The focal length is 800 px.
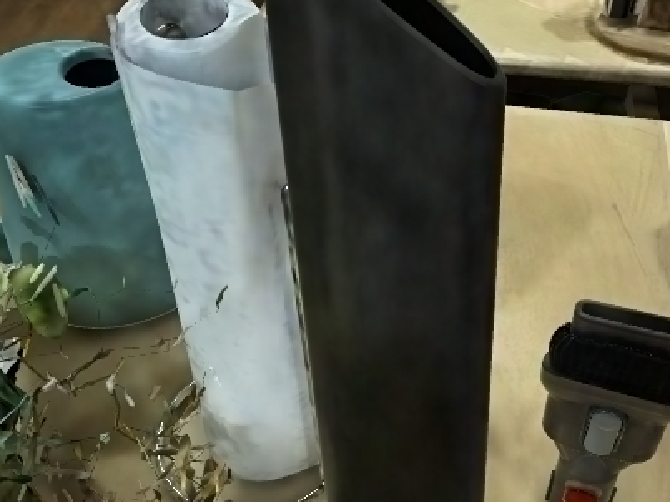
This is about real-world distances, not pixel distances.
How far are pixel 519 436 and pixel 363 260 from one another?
412mm

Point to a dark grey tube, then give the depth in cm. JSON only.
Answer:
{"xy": [406, 271], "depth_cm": 12.2}

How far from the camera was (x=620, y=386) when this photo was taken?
1.170ft

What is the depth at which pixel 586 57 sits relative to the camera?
59.39 inches

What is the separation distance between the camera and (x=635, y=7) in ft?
5.23

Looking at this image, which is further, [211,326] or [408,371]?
[211,326]

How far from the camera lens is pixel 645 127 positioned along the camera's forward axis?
761mm

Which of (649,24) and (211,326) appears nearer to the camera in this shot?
(211,326)

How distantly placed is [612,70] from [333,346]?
148.1 cm

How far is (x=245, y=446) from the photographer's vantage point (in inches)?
17.99

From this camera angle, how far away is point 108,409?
537 millimetres

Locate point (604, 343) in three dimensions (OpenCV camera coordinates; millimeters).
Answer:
(122, 42, 350)

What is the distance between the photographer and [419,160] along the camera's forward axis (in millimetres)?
112

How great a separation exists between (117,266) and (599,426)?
0.34m

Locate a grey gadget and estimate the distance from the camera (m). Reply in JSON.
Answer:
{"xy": [640, 376], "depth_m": 0.349}

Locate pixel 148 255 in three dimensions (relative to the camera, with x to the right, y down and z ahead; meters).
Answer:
(-0.128, 0.004, 0.566)

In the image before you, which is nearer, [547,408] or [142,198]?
[547,408]

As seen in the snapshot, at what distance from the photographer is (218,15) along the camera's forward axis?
34.9 centimetres

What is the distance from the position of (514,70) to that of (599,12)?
0.29 m
